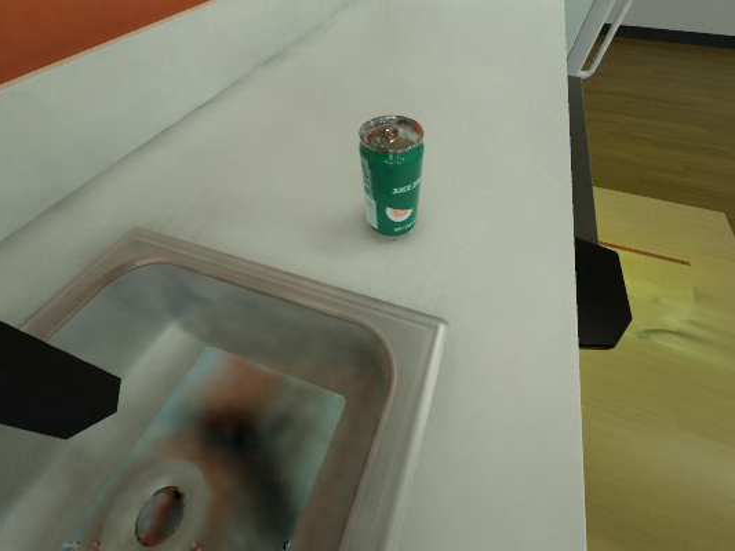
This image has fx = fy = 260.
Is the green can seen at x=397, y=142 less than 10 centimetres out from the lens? no
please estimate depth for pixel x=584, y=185 about 36.7 centimetres
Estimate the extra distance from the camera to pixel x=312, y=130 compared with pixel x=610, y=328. about 18.5 centimetres
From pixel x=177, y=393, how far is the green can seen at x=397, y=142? about 37.3 centimetres
